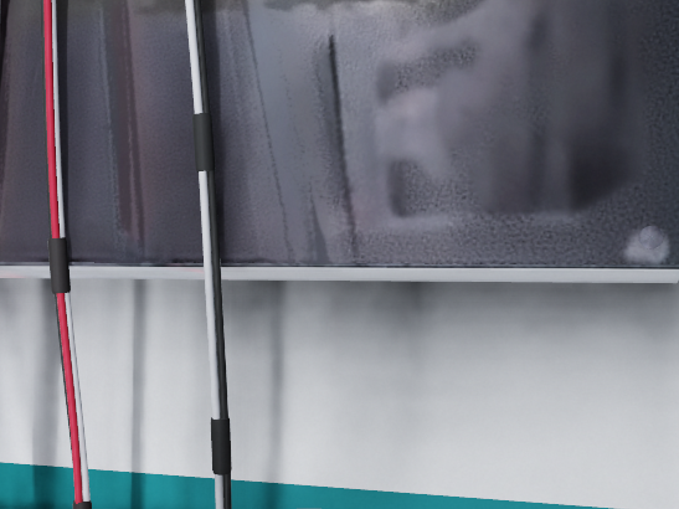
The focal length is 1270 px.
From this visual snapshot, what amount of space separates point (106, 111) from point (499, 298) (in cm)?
7.5

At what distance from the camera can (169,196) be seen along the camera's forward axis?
20.6 cm

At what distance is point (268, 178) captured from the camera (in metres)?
0.203

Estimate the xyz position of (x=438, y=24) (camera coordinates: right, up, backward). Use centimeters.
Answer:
(1.5, 3.6, -20.1)

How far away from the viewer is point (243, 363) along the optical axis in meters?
0.229

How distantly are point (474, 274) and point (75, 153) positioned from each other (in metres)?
0.070

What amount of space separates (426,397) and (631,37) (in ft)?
0.229

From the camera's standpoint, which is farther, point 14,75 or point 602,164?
point 14,75

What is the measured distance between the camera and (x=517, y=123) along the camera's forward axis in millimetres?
196

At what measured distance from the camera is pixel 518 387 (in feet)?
0.719

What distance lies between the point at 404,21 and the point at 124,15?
4.7 cm

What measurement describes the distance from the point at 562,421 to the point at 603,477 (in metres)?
0.011

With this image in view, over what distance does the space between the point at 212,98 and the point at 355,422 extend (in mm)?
62

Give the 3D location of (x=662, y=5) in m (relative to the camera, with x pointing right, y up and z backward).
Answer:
(0.048, 0.037, -0.194)

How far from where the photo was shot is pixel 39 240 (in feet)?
0.690

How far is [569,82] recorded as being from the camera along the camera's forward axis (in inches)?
7.69

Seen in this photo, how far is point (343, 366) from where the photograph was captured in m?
0.226

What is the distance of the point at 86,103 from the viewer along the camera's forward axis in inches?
8.32

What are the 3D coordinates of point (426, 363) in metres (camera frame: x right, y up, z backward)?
(0.015, -0.019, -0.223)
